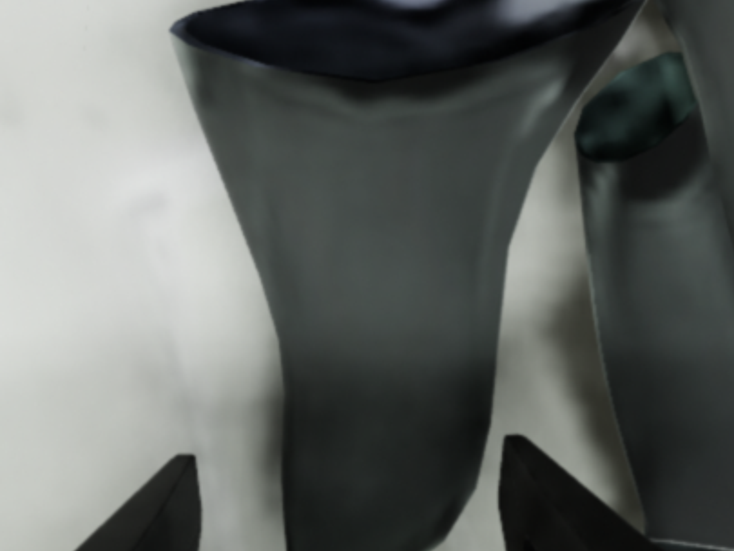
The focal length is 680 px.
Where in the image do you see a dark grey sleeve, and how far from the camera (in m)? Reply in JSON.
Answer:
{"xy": [386, 299], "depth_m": 0.093}

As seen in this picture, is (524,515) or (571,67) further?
(524,515)

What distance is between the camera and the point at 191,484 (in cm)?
10.6

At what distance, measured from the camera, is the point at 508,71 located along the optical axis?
69 mm

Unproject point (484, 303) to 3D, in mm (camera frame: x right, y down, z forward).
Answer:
(16, 4, 95)

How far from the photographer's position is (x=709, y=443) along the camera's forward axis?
10.4cm

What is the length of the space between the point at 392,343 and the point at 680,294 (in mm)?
39

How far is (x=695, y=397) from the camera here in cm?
9.8

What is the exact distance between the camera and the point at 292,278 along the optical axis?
0.09 metres

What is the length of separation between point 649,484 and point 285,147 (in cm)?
8.3

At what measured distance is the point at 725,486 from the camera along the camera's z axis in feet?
0.36

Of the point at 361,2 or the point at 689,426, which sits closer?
the point at 361,2

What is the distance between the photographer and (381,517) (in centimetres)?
12.1

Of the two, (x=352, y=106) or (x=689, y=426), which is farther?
(x=689, y=426)

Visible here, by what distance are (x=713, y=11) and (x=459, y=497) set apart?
0.09 metres

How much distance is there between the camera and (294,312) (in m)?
0.10

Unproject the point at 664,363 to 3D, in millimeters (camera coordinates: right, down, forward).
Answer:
(40, 12, 94)

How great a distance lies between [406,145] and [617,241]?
0.03 meters
